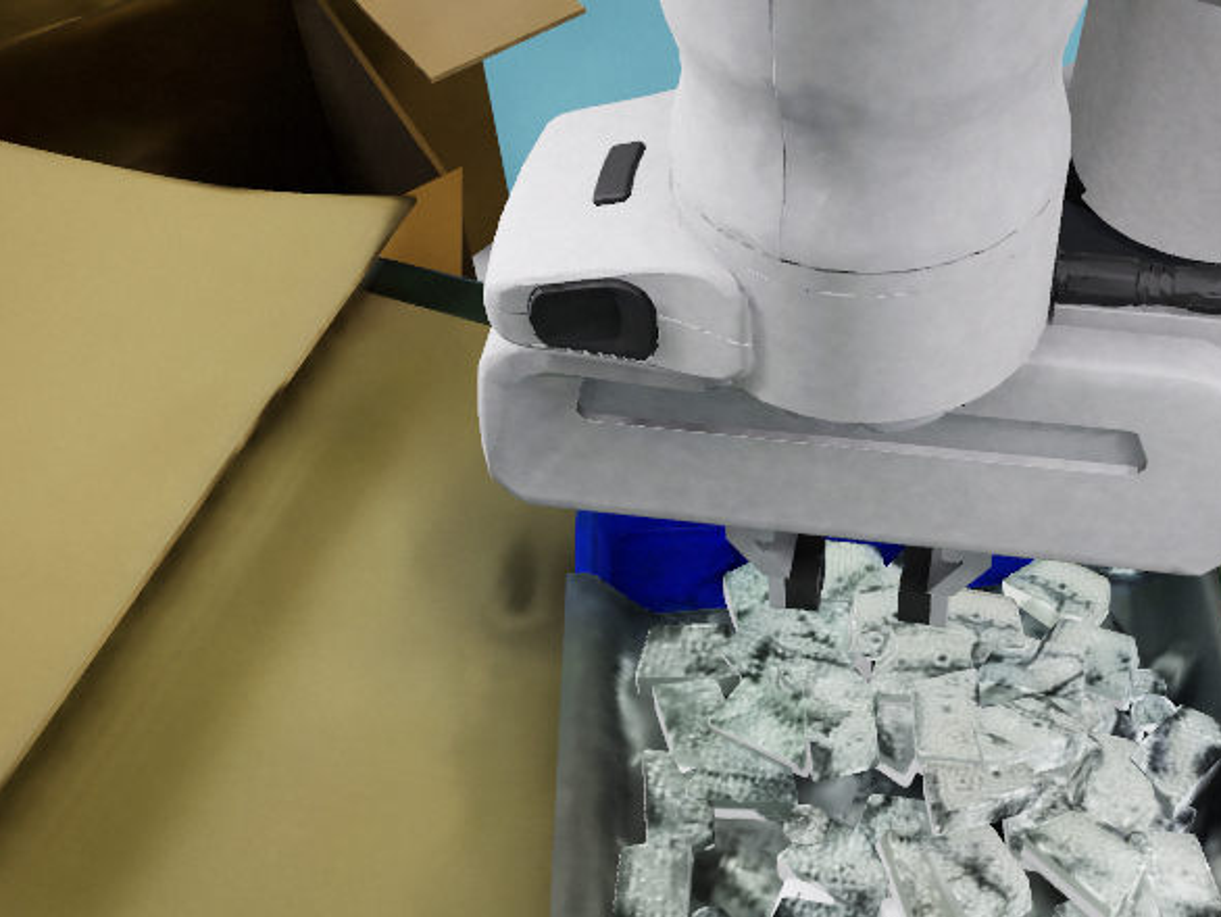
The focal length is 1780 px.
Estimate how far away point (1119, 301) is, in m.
0.413
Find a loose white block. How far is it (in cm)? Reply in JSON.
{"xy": [1084, 865], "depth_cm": 59.2}
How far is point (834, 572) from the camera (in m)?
0.678
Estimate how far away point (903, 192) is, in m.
0.356
